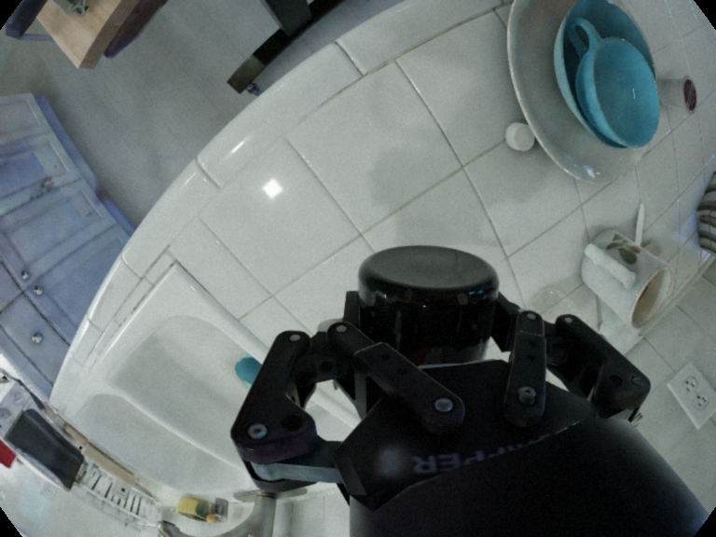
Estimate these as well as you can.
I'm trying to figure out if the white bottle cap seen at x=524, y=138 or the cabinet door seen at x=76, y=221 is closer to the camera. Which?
The white bottle cap.

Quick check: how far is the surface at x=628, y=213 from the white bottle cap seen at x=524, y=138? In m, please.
0.213 m.

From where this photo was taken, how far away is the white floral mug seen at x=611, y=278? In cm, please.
24.3 cm.

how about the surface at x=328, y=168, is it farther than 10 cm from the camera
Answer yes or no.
Yes.

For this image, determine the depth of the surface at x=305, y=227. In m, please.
0.263 m.

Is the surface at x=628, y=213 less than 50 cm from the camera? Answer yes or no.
Yes.

